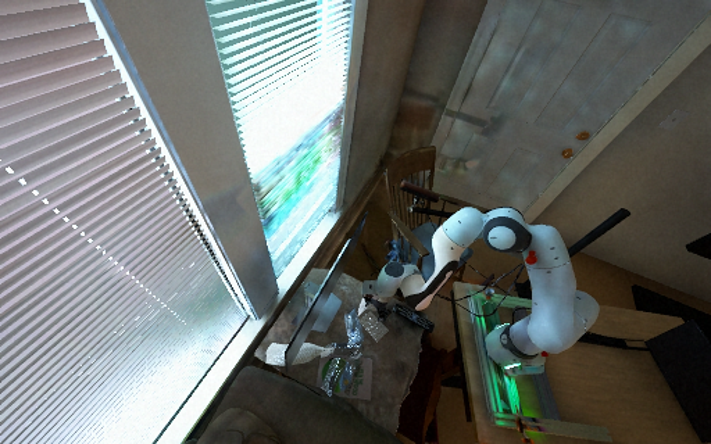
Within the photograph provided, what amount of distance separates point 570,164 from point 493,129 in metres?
0.610

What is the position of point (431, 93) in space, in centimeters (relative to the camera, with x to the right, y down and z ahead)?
(59.9, -101.6, 208.6)

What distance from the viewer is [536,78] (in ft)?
5.703

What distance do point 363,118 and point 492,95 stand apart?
107.7 centimetres

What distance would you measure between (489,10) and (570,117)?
890 mm

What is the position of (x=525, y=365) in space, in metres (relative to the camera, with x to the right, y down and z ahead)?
(0.635, 0.536, 0.984)

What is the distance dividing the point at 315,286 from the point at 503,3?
1.926m

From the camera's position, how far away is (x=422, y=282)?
989 mm

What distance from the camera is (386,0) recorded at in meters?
1.153

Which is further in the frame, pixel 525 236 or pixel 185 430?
pixel 185 430

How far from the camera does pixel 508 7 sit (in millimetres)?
1568

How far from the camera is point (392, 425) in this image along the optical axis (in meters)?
1.031

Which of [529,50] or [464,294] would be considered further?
[529,50]

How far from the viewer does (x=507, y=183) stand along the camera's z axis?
7.572ft

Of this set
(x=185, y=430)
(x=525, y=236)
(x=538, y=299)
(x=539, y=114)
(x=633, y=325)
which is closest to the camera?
(x=525, y=236)

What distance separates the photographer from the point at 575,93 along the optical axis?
67.12 inches

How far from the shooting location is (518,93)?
1.834m

